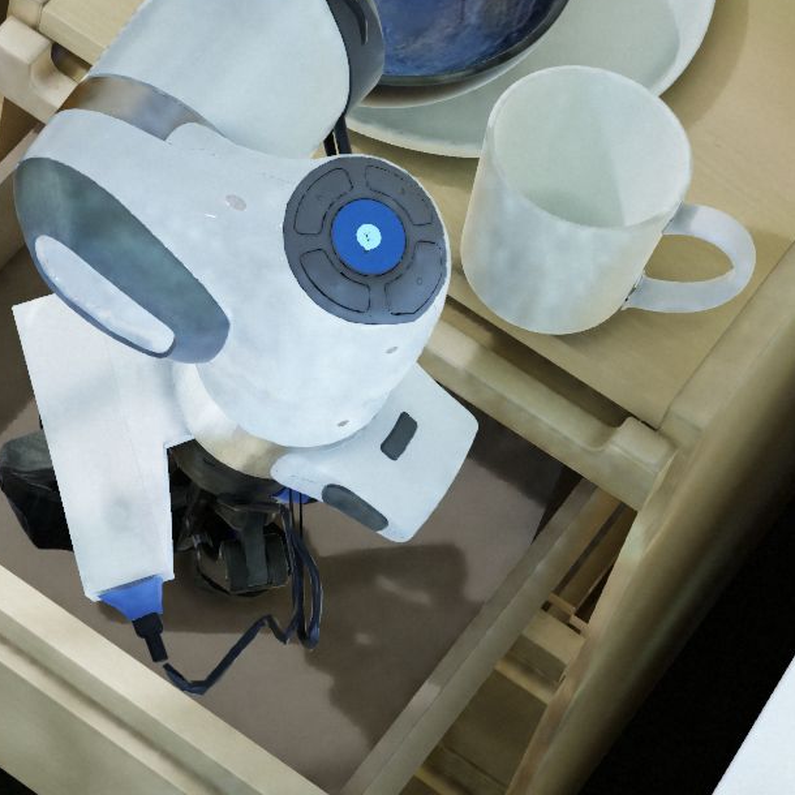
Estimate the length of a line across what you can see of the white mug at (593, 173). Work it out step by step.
Actual size ≈ 11.4 cm
Opposite edges: (575, 65), (617, 309)
Size in pixels = sqrt((617 - 575)^2 + (309 - 65)^2) = 248 px
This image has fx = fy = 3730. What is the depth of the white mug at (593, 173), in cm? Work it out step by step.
Depth = focal length * actual size / size in pixels = 3730 * 11.4 / 248 = 171.5 cm
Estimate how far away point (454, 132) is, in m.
1.776
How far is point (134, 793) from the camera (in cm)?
171.8
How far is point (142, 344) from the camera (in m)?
1.530
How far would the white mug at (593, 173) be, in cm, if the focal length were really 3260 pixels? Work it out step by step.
Depth = focal length * actual size / size in pixels = 3260 * 11.4 / 248 = 149.9 cm
